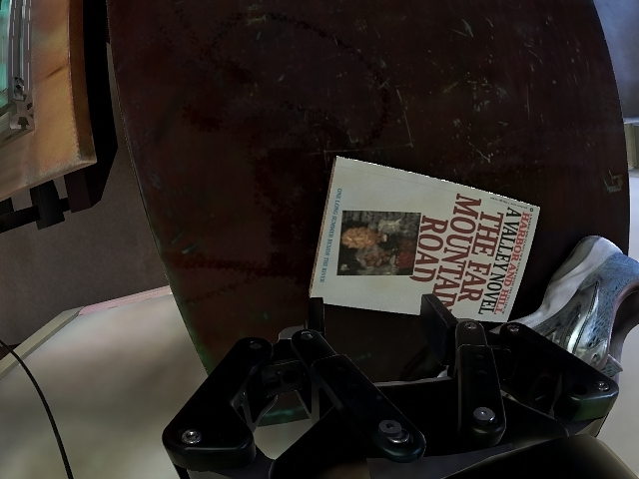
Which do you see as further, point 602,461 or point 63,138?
point 63,138

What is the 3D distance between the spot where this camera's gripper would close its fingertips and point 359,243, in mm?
70

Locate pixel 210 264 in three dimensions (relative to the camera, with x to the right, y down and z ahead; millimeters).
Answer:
(-85, 20, 247)

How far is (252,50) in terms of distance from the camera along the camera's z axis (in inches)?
8.37

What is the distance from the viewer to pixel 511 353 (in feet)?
0.368

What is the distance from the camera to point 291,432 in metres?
0.348

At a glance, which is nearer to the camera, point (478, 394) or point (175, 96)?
point (478, 394)

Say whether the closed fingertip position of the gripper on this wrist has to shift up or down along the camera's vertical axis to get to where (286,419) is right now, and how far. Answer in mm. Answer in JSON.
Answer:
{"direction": "down", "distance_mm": 133}

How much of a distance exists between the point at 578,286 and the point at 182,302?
1.127 ft

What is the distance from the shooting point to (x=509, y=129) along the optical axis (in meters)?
0.236

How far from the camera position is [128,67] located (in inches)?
8.15

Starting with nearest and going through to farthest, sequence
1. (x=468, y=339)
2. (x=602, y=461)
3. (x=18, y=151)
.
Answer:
(x=602, y=461)
(x=468, y=339)
(x=18, y=151)

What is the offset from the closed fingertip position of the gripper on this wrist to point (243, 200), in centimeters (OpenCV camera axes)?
(-8.3, -6.9, 6.5)

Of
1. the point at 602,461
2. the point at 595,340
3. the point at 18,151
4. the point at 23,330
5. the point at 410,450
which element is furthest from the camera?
the point at 23,330

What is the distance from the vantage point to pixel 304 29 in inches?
8.31

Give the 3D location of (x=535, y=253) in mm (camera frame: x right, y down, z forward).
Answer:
(201, 13, 263)

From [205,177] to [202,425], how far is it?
19.2cm

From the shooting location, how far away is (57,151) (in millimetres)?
230

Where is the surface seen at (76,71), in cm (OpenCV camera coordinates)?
(-22.7, -15.7, 22.3)

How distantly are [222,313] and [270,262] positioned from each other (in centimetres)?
6.0

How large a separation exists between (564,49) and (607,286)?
22.3 cm

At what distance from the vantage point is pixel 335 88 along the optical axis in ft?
0.732

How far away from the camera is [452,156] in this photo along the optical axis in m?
0.239

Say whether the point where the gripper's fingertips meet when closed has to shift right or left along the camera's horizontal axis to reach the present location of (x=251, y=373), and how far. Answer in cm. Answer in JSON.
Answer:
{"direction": "left", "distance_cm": 5.0}

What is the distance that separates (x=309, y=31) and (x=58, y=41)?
0.790ft

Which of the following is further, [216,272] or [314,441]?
[216,272]

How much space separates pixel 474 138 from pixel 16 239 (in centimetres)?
155.5
